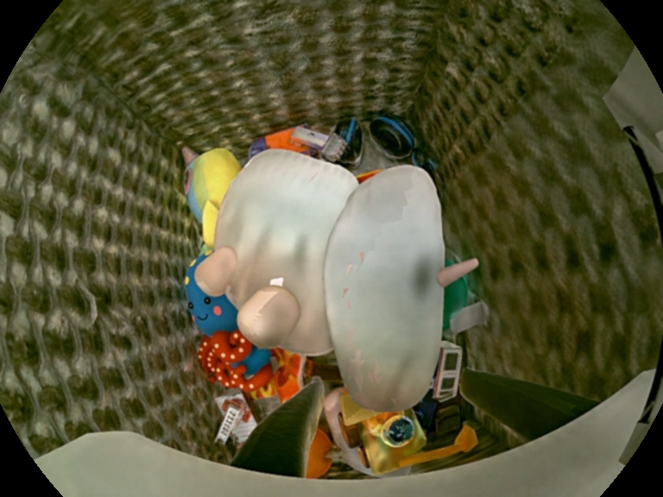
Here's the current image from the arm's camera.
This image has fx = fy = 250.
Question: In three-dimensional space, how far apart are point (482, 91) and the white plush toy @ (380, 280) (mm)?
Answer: 194 millimetres

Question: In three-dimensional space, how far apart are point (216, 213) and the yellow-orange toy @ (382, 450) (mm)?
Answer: 291 millimetres

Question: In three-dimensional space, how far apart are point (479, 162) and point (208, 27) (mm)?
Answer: 279 millimetres

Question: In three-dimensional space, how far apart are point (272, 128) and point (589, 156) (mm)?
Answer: 333 millimetres

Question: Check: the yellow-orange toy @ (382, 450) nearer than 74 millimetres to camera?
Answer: no

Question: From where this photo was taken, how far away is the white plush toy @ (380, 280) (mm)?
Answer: 155 millimetres

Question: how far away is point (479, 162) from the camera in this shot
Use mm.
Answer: 203 millimetres

